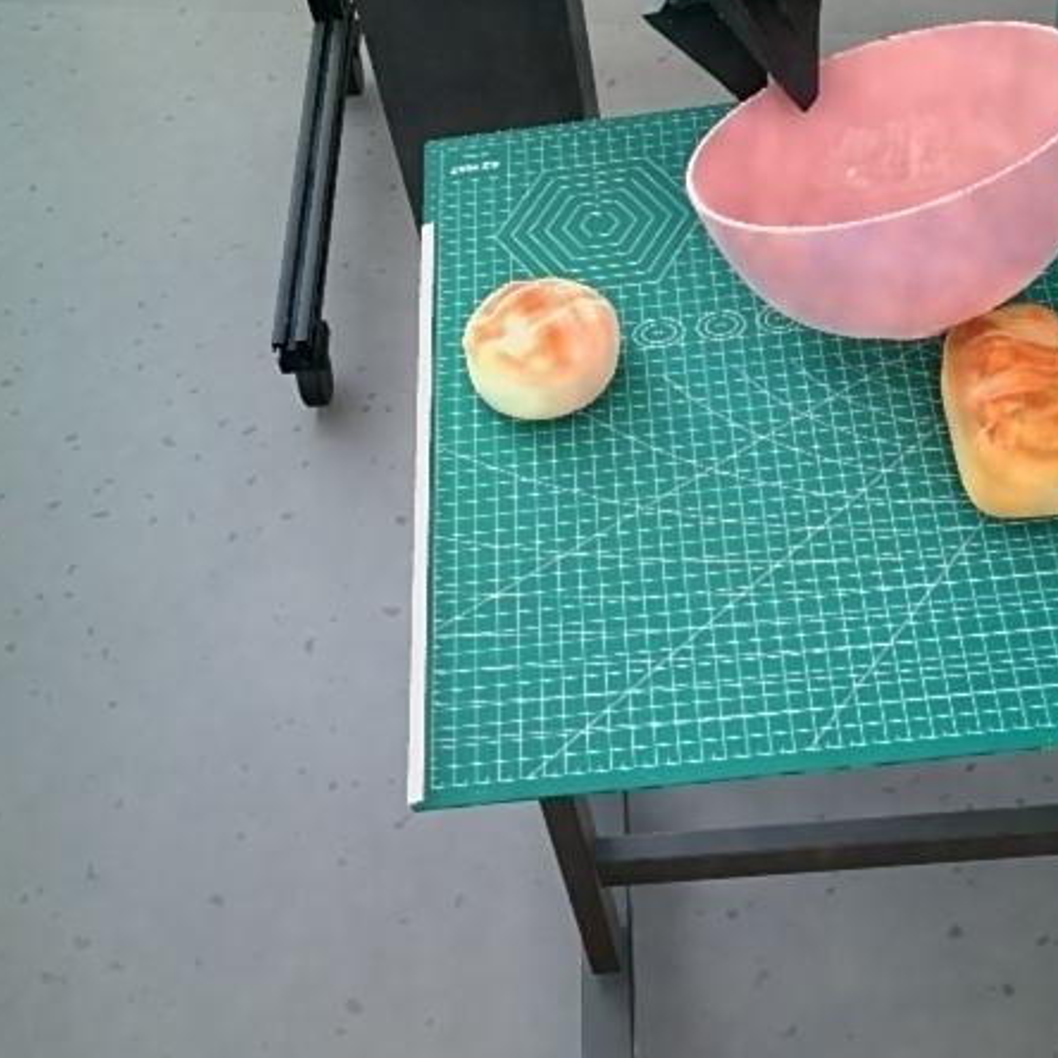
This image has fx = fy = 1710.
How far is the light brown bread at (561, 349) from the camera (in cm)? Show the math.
Actual size ≈ 7.8 cm
Endpoints: (465, 349), (618, 349)
Size in pixels = 618 − 465 = 153 px
Distance from the camera = focal length × actual size / size in pixels = 1710 × 7.8 / 153 = 87.2 cm
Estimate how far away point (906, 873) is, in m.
1.49
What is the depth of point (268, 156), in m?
2.19
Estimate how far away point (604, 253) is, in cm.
94.4
